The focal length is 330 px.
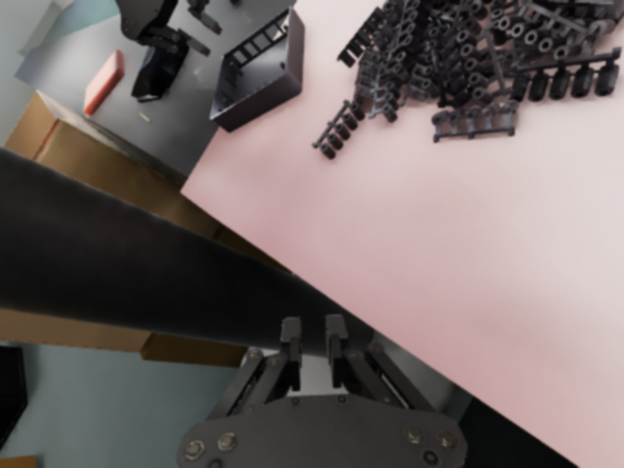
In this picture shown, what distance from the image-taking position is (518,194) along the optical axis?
18.4cm

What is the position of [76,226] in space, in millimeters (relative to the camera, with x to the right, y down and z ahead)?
(-197, -6, 269)

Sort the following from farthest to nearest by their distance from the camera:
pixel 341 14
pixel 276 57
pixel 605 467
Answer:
1. pixel 276 57
2. pixel 341 14
3. pixel 605 467

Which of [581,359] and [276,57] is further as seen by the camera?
[276,57]

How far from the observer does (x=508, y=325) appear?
165 mm

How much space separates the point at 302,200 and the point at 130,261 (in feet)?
0.56

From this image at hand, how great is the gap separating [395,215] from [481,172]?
0.06 metres

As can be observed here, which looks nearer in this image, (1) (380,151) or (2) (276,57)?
(1) (380,151)

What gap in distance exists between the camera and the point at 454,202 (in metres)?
0.20

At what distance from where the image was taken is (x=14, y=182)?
24.3 centimetres

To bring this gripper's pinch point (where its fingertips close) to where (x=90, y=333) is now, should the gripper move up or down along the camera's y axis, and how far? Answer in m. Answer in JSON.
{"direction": "down", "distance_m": 0.193}

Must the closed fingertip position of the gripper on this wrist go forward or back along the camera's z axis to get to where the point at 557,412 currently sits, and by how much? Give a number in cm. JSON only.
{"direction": "back", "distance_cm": 2.9}

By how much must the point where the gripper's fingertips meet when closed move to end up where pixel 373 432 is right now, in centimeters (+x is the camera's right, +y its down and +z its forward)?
(1.9, 1.7, -6.6)

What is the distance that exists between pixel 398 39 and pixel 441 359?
0.738ft

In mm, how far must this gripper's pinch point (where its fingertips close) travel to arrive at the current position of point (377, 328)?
51

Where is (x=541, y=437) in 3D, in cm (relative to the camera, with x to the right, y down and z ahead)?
(9.9, 8.8, 14.3)

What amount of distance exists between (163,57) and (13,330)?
637 millimetres

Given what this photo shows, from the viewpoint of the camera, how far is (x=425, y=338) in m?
0.18

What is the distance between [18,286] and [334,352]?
262 millimetres

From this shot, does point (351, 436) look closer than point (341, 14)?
Yes

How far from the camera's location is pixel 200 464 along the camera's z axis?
0.10 m

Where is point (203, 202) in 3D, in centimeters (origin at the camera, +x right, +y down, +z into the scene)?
(-12.3, -3.6, 36.9)

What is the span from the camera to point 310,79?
1.106 feet

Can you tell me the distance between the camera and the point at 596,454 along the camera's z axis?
0.13 m

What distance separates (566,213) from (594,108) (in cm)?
6.2

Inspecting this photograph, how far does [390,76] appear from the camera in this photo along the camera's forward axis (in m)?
0.26

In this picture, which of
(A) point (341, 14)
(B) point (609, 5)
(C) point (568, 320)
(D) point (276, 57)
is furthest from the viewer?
(D) point (276, 57)
